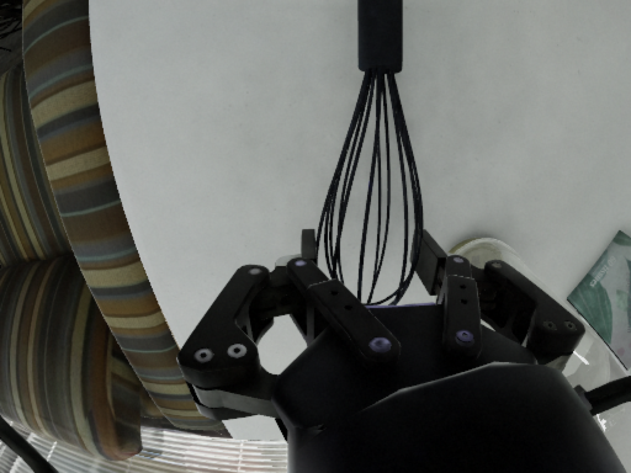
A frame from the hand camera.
[request] From where this photo was taken, how far away is the point at (216, 122)? Answer in centimetres.
[reply] Measured from the camera, the point at (216, 122) is 19 cm away.
[request] what is distance of the black whisk located at (386, 36) to the camera
Answer in centimetres.
[reply] The distance from the camera to the black whisk located at (386, 36) comes out to 11 cm.
[request] How far from the camera would you say the point at (351, 243) is? Answer in centimetres.
[reply] In this image, the depth of the point at (351, 243) is roughly 24 cm.
[request] Can you estimate how far the point at (178, 242) is from the black whisk located at (386, 36)? Answer in centimetres.
[reply] The estimated distance from the point at (178, 242) to the black whisk located at (386, 36) is 21 cm.
[request] Estimate the distance between the camera and the point at (65, 27). Answer in centimetres.
[reply] The point at (65, 27) is at a depth of 18 cm.
[request] Depth check: which is nearer the camera, the point at (557, 152) or the point at (487, 17)?
[reply] Measured from the camera, the closer of the point at (557, 152) and the point at (487, 17) is the point at (487, 17).
[request] Can you tell how far the point at (491, 181) is from the camera? Answer in centimetres.
[reply] In camera coordinates, the point at (491, 181) has a depth of 22 cm.
[request] From where this photo was taken, how far away is the point at (178, 242)? Answer in centimetres.
[reply] In camera coordinates, the point at (178, 242) has a depth of 23 cm.
